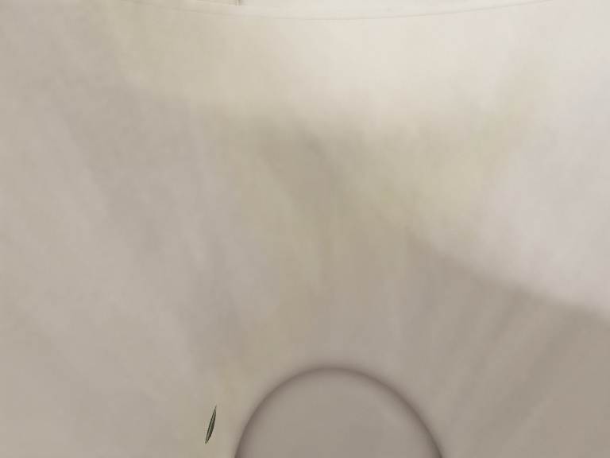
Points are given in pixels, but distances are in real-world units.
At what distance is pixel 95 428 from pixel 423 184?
7.3cm

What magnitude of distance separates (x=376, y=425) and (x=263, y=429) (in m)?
0.034

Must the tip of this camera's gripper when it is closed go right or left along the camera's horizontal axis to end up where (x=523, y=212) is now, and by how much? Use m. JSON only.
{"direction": "right", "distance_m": 0.034}

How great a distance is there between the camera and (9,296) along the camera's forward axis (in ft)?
0.078

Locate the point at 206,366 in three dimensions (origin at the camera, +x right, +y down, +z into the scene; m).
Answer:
(-0.024, 0.033, 0.067)

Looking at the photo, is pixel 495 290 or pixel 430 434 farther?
pixel 430 434

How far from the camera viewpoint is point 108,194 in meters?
0.043

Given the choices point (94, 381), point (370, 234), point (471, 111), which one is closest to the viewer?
point (94, 381)

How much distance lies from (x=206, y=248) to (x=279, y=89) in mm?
41

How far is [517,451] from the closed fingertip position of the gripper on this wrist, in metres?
0.052

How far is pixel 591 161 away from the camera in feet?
0.149

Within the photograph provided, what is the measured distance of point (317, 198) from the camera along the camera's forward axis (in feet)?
0.259

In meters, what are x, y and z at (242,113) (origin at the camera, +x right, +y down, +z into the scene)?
(-0.014, -0.026, 0.064)

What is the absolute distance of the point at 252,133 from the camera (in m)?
0.067

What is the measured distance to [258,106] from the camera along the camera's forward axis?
66 millimetres

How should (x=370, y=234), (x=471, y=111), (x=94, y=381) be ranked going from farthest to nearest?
1. (x=370, y=234)
2. (x=471, y=111)
3. (x=94, y=381)

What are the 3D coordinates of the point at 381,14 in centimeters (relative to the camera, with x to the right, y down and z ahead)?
(1.7, -4.7, 6.2)

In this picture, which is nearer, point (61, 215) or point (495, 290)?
point (61, 215)

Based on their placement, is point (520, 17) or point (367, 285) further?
point (367, 285)

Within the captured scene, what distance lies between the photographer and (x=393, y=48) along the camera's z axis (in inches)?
2.52

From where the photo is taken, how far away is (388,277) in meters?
0.084

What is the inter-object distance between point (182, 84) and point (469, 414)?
0.324 feet

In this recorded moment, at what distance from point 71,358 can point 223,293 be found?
0.043m

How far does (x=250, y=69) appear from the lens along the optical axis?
6.2 centimetres

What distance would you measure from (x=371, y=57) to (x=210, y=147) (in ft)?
0.139

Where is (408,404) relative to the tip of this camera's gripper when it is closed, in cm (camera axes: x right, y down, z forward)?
(2.5, 1.0, -0.3)
